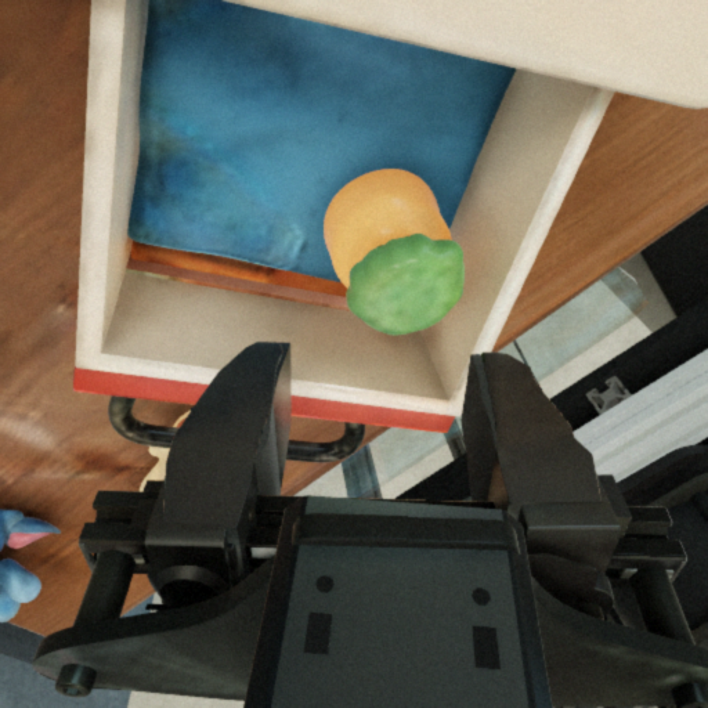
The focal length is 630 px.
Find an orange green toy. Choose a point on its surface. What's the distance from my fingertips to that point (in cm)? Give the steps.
Where the fingertips would meet: pixel (377, 392), depth ≈ 14.5 cm
Orange green toy: pixel (374, 263), depth ≈ 16.3 cm
Forward = object depth - fingertip depth = 16.3 - 14.5 = 1.8 cm
Right of the fingertips ≈ 0.0 cm
Down from the fingertips ≈ -3.2 cm
Straight-line distance = √(forward² + right² + down²) = √(1.8² + 0.0² + (-3.2)²) = 3.7 cm
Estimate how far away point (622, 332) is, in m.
1.16
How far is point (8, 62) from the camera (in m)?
0.19
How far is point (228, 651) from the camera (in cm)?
8.7
